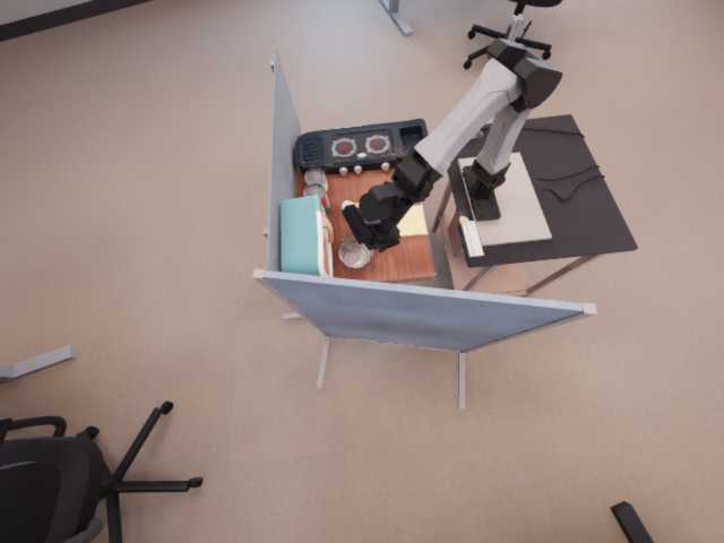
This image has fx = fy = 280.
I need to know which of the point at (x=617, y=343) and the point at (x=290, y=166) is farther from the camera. The point at (x=617, y=343), by depth.
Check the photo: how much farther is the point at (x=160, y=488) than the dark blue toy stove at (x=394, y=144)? The gap is 25.4 centimetres.
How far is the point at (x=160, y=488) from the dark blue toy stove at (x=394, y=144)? About 165.0 centimetres apart.
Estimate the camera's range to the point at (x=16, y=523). Around 67.9 centimetres.
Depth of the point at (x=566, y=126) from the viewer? That's 96.2 centimetres.
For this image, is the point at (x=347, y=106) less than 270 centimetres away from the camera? yes
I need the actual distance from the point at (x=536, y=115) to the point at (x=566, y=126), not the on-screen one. Just about 121.3 centimetres.
